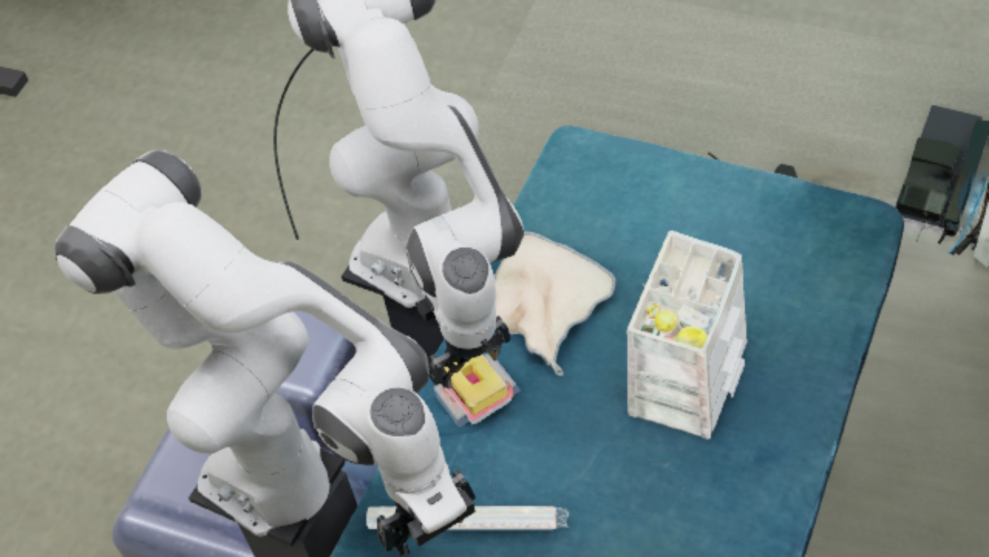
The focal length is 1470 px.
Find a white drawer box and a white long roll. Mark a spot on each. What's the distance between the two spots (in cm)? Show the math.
White drawer box: pixel (688, 403), depth ≈ 236.3 cm
White long roll: pixel (510, 522), depth ≈ 233.3 cm
Gap in the image plane ≈ 34.1 cm
Depth gap = 236.3 - 233.3 = 3.0 cm
Distance = sqrt(gap in the image plane^2 + depth gap^2) = sqrt(34.1^2 + 3.0^2) = 34.2 cm
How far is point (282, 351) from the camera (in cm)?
216.1
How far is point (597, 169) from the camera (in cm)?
280.4
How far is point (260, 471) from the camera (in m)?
2.29
